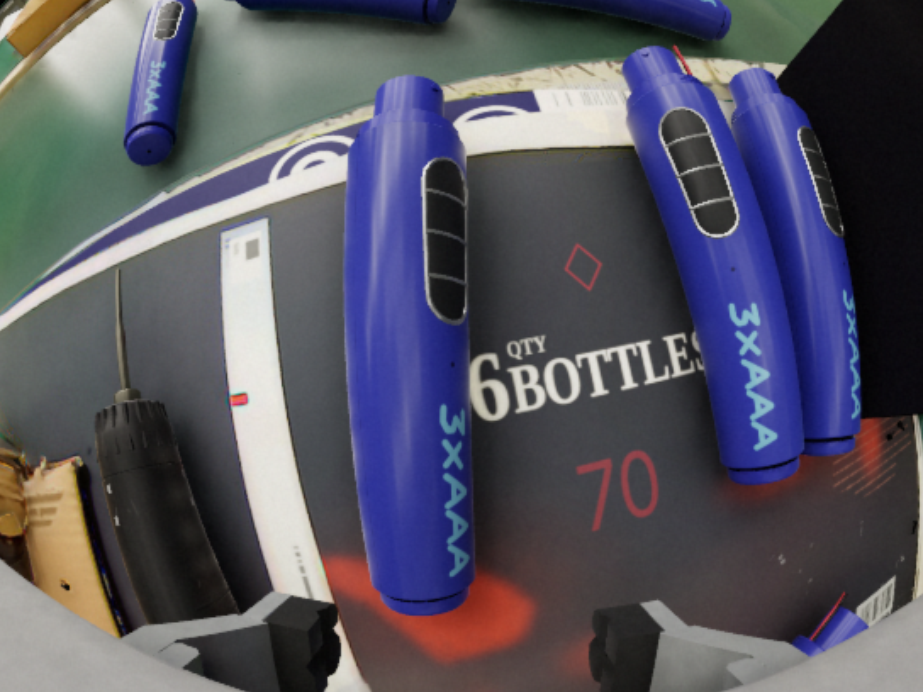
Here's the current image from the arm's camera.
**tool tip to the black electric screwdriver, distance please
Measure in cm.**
11.2

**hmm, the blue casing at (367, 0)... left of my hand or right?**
left

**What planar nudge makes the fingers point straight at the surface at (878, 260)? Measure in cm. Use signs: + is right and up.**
[+15.7, +10.2]

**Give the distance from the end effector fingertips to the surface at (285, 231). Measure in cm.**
15.1

